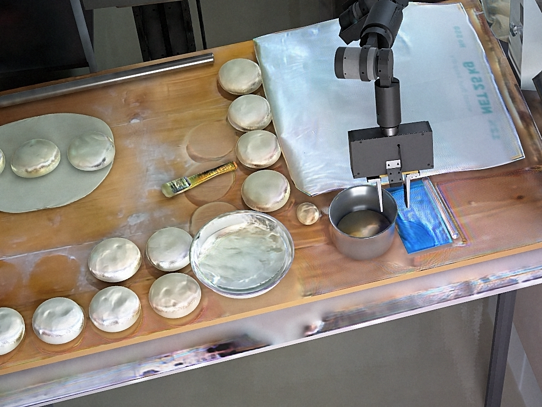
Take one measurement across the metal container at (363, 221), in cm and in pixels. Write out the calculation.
Physical size ≈ 15.2 cm
Opposite edges: (363, 184), (363, 259)
Size in the image = 259 − 184 = 75 px
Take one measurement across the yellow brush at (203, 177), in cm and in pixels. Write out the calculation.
Physical size ≈ 16.9 cm
Opposite edges: (162, 192), (237, 165)
Size in the image = √((237 − 162)² + (192 − 165)²) = 80 px
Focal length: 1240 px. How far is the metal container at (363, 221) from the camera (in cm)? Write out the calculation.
Depth = focal length × physical size / size in the image = 1240 × 15.2 / 75 = 251.3 cm
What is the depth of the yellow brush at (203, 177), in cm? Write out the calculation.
Depth = focal length × physical size / size in the image = 1240 × 16.9 / 80 = 261.9 cm
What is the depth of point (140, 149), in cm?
270.1
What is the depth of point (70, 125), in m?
2.756
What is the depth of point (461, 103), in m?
2.665
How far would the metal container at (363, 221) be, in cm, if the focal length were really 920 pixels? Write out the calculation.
Depth = focal length × physical size / size in the image = 920 × 15.2 / 75 = 186.5 cm
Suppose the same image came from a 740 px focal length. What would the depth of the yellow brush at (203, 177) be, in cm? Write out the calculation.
Depth = focal length × physical size / size in the image = 740 × 16.9 / 80 = 156.3 cm
